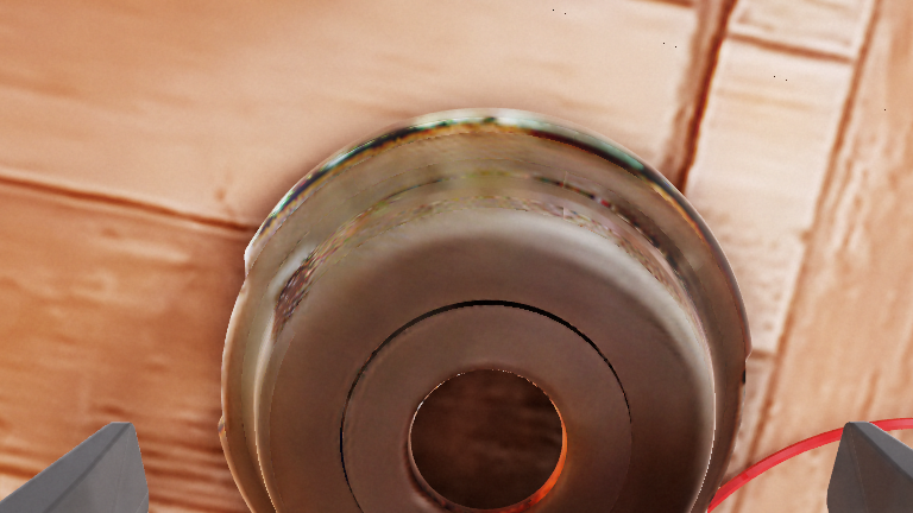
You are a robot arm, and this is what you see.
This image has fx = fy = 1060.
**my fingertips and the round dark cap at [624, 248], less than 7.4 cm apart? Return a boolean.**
true

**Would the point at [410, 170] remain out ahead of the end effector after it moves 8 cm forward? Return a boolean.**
false

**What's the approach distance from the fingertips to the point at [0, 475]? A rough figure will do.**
about 3 cm

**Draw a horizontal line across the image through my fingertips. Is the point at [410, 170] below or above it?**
above

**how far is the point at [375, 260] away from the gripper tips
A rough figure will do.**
about 3 cm

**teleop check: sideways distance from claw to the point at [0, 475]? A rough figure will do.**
left: 8 cm

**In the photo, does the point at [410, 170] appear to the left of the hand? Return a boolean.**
true

